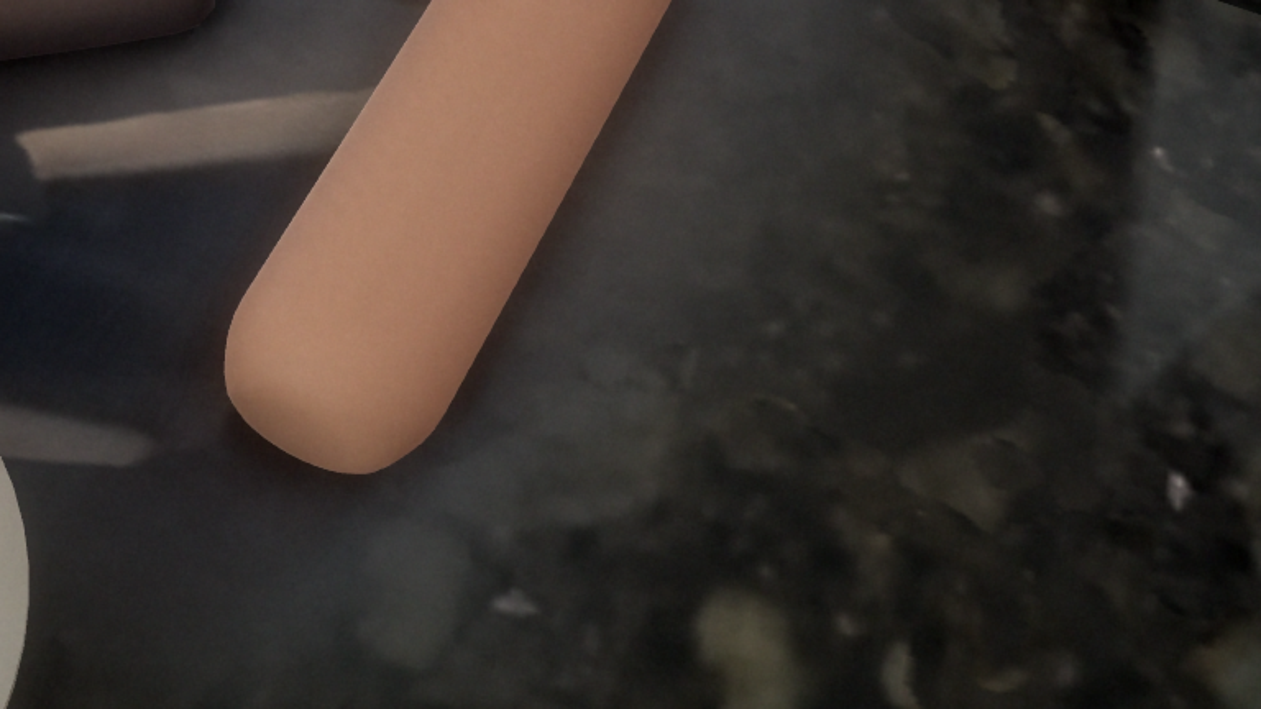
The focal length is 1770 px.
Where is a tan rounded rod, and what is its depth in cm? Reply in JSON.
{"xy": [381, 228], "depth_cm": 31.1}
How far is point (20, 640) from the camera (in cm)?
25.5
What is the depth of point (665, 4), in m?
0.36
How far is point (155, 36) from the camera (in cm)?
36.2
